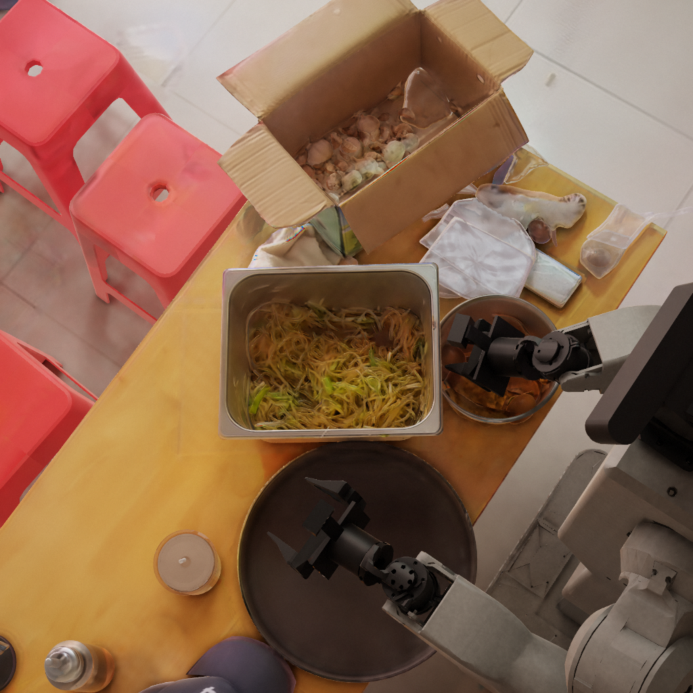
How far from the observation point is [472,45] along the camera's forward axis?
1804 millimetres

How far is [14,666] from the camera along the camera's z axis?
5.747 ft

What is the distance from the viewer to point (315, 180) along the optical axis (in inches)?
75.27

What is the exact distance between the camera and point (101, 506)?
1.823 m

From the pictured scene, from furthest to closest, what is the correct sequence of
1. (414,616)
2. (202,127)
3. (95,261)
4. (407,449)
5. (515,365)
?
(202,127) > (95,261) > (407,449) > (515,365) > (414,616)

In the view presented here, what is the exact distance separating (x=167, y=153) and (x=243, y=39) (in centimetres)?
71.4

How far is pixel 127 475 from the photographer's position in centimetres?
183.5

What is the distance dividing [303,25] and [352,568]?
838mm

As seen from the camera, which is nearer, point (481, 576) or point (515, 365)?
point (515, 365)

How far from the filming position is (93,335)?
2.719 m

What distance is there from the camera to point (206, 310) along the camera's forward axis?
75.18 inches

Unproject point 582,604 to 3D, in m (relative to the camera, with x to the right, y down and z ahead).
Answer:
(0.375, 0.409, 1.873)

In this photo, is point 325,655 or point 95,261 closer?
point 325,655

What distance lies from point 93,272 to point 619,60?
4.429ft

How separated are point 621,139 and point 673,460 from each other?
5.958 feet

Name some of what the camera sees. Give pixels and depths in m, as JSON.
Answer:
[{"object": "shredded food", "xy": [300, 356], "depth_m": 1.850}, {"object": "stainless steel pan", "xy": [352, 288], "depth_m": 1.804}, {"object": "cardboard box", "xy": [471, 66], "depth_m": 1.812}]

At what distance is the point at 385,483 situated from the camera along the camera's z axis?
180.0 cm

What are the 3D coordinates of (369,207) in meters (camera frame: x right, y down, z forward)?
(0.034, -0.206, 1.744)
